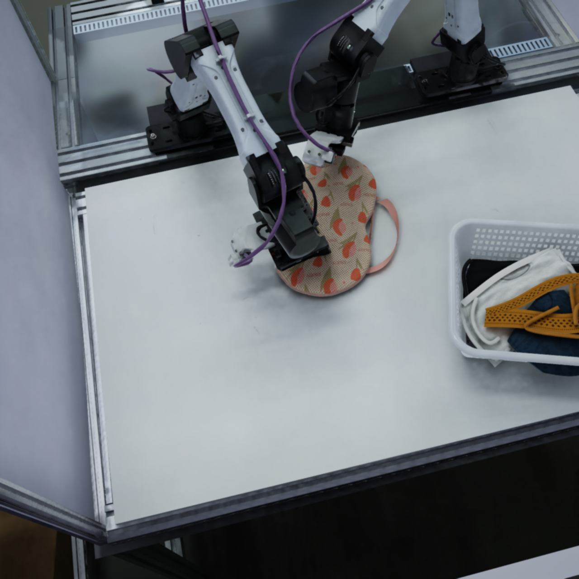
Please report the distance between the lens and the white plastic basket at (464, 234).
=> About 115.6 centimeters
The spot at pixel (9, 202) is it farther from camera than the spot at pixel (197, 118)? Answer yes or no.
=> No
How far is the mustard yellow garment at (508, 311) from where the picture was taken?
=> About 109.2 centimeters
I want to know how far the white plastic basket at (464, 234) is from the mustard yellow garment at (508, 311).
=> About 16.3 centimeters
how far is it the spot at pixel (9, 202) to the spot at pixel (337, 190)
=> About 59.6 centimeters
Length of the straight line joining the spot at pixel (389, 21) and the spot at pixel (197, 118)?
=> About 44.3 centimeters
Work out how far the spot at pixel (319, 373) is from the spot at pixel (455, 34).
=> About 73.4 centimeters
